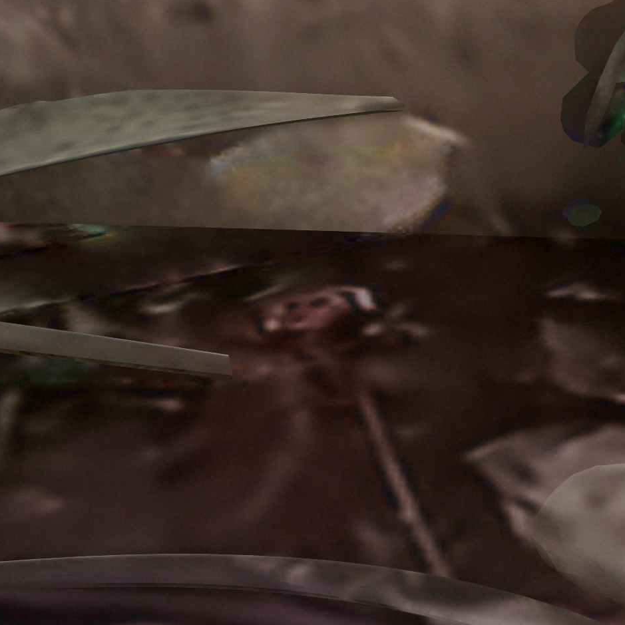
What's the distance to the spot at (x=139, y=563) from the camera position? 366 mm
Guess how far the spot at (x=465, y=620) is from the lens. 340 mm
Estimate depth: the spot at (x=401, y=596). 347 mm
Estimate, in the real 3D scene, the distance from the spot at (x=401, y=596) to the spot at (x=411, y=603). 4 mm
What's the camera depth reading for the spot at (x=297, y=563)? 362 mm
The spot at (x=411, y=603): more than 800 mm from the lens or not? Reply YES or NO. NO
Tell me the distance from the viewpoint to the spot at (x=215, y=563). 364 mm
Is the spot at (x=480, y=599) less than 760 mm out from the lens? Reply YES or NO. YES
